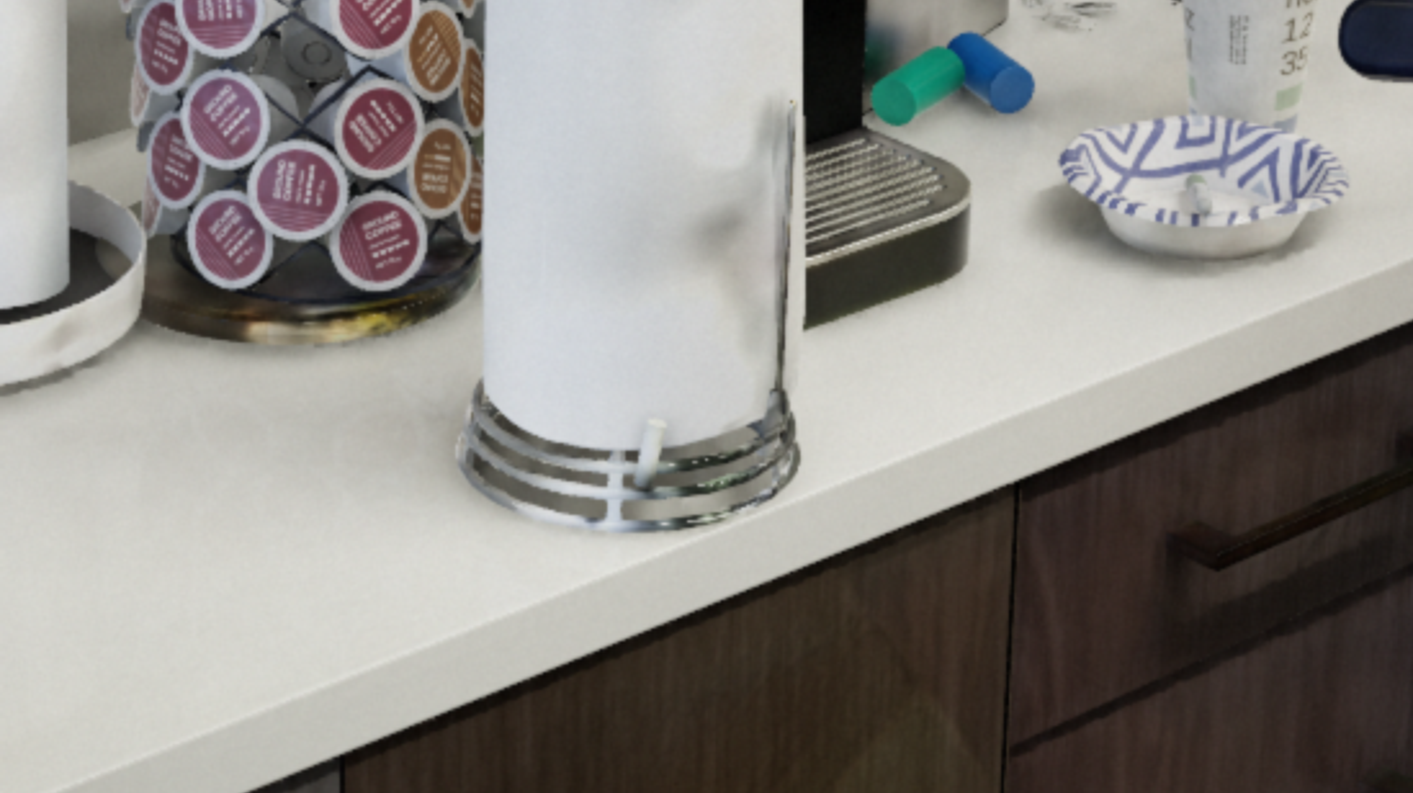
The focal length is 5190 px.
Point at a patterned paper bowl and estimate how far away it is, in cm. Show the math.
Position in the image: (1141, 181)
Endpoints: (1075, 189), (1348, 189)
Size in the image = 1348 - 1075 = 273 px
True size ≈ 14.9 cm
Distance from the camera = focal length × true size / size in the image = 5190 × 14.9 / 273 = 283.3 cm
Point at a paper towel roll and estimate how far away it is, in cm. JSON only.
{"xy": [603, 194], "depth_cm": 240.0}
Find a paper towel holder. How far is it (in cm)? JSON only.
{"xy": [618, 467], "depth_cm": 245.4}
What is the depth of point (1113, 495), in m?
2.701
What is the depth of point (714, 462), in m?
2.465
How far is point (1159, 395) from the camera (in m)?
2.682
